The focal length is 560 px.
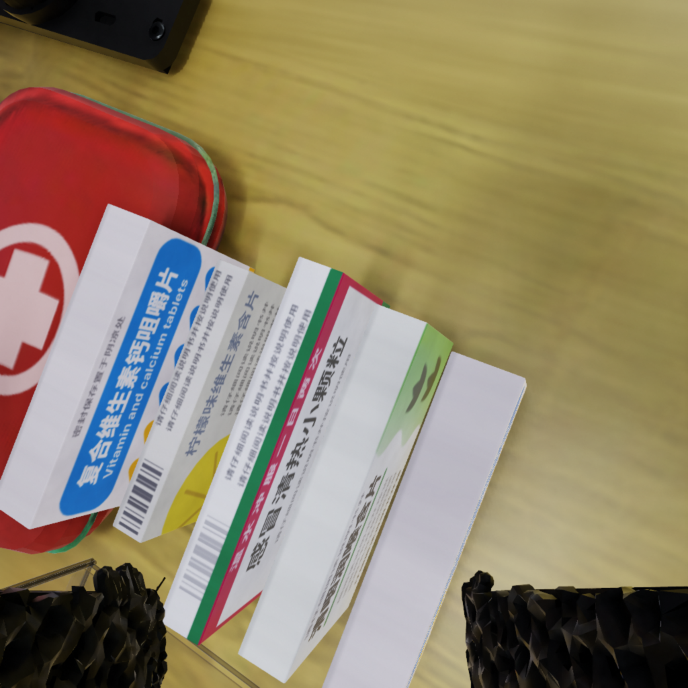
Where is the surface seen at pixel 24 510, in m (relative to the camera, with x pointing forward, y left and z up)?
(0.204, 0.116, -0.060)

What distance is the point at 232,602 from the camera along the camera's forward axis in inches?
7.84

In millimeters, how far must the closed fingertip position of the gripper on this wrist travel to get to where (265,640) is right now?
113

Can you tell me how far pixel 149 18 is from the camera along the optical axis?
28.8 cm

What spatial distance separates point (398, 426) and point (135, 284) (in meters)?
0.107

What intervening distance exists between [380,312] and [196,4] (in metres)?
0.217

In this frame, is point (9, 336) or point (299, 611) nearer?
point (299, 611)

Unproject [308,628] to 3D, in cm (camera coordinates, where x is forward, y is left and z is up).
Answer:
(18.0, 1.1, -9.1)

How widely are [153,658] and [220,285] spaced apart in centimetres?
14.6

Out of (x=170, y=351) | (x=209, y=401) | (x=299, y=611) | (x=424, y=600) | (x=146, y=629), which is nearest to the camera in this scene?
(x=146, y=629)

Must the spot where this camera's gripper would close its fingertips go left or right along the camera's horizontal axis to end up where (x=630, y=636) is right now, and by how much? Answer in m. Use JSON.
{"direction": "right", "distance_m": 0.024}

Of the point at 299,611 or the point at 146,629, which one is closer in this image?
the point at 146,629

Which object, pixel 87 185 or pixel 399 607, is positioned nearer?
pixel 399 607

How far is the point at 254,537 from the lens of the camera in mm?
196

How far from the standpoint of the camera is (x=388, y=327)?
0.178m

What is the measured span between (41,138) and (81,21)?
0.089 m

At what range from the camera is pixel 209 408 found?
216mm

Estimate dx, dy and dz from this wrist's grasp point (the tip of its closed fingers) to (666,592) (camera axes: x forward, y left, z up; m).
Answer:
(-0.049, -0.024, 0.028)

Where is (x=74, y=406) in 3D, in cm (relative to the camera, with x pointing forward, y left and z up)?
(20.2, 9.6, -2.2)

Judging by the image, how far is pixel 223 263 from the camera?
20.8 centimetres

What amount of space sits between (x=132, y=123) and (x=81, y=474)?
0.154 meters

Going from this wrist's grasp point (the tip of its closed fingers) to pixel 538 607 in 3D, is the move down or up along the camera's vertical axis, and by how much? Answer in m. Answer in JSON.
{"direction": "up", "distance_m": 0.018}

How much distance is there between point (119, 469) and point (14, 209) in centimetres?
13.1

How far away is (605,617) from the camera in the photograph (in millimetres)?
41

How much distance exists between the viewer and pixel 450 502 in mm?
154

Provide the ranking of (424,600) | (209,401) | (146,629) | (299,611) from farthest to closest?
(209,401) → (299,611) → (424,600) → (146,629)

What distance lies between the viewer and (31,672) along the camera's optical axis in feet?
0.160
